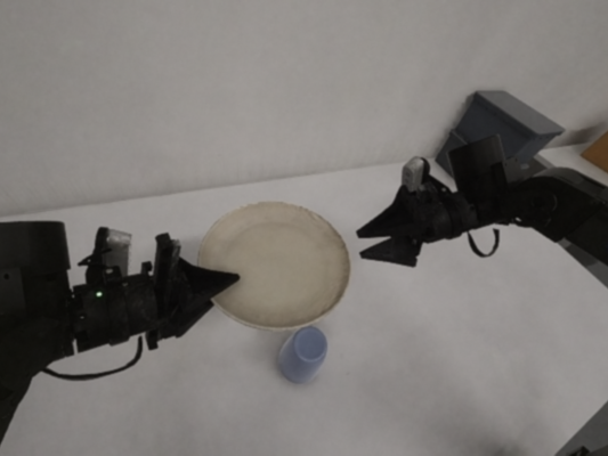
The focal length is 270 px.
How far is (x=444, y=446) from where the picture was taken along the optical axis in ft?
1.48

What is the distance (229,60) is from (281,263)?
0.41 m

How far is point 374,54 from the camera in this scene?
2.008ft

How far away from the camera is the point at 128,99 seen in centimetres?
49.6

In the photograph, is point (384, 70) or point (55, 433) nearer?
point (55, 433)

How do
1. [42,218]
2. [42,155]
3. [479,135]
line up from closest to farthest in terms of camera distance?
[42,155] → [42,218] → [479,135]

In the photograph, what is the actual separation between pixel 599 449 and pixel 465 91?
2.882 ft

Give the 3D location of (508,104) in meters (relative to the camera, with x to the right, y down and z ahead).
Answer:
(0.629, -0.381, 0.805)

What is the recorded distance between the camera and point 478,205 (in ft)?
1.11

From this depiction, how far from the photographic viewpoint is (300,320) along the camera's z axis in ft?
1.01

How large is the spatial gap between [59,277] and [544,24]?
1196 millimetres

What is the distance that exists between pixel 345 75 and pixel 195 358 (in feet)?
2.19

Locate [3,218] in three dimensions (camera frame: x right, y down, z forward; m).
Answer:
(-0.616, -0.020, 0.569)

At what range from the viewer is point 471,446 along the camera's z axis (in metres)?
0.46

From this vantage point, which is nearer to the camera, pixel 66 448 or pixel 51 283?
pixel 51 283

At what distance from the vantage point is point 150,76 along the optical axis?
48.2cm

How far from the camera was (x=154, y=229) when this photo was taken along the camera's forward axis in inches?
24.23
